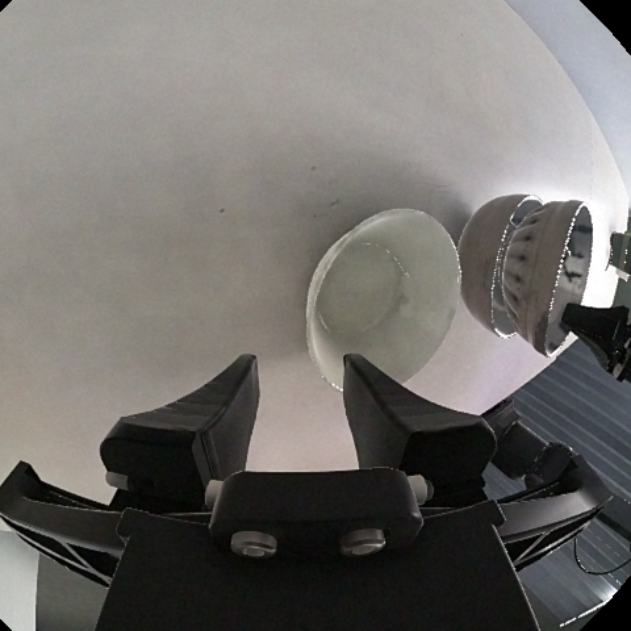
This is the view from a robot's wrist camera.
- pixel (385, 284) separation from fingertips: 14cm
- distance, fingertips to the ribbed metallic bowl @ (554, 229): 20cm
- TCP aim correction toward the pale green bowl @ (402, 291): 9cm to the right, 0cm up
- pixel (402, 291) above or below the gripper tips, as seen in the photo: above
